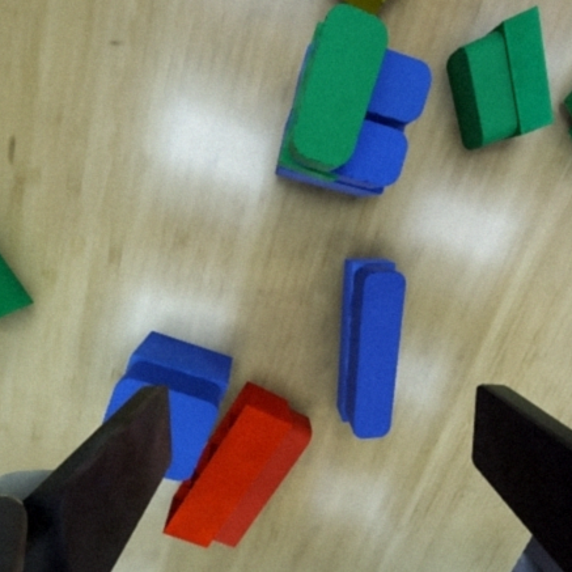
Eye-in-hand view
depth to the long blue toy brick @ 364,348 (centimetres) ... 20.4
closer one (the red toy brick @ 210,508, the small green toy brick @ 507,109) ... small green toy brick
the long blue toy brick @ 364,348 real-world length (centimetres) ... 12.8
range the long blue toy brick @ 364,348 to the small green toy brick @ 507,109 (centimetres) ... 17.1
